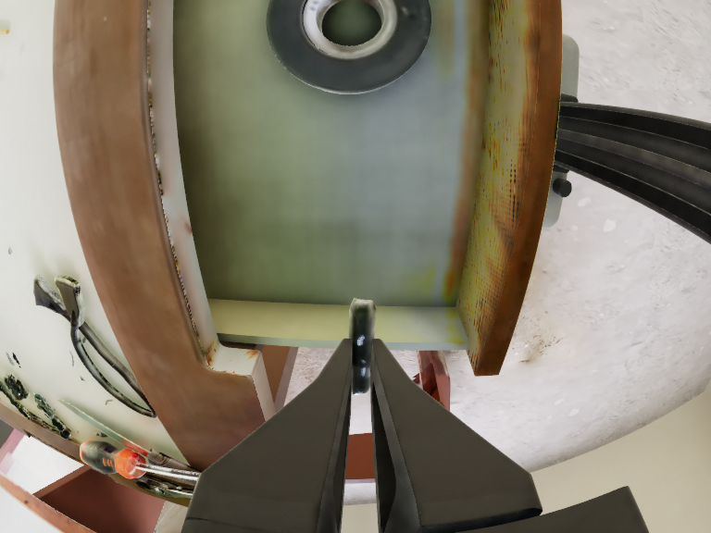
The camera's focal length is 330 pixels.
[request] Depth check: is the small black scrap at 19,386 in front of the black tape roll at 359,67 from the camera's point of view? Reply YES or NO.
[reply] NO.
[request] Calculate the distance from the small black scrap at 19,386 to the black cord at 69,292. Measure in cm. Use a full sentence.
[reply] The distance from the small black scrap at 19,386 to the black cord at 69,292 is 26 centimetres.
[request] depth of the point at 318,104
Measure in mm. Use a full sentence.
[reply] In this image, the depth of the point at 318,104 is roughly 156 millimetres.
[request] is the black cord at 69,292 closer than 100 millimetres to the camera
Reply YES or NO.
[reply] NO.
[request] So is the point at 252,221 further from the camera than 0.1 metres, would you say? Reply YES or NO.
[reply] YES.
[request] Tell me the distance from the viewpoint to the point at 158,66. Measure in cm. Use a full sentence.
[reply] The point at 158,66 is at a depth of 10 centimetres.
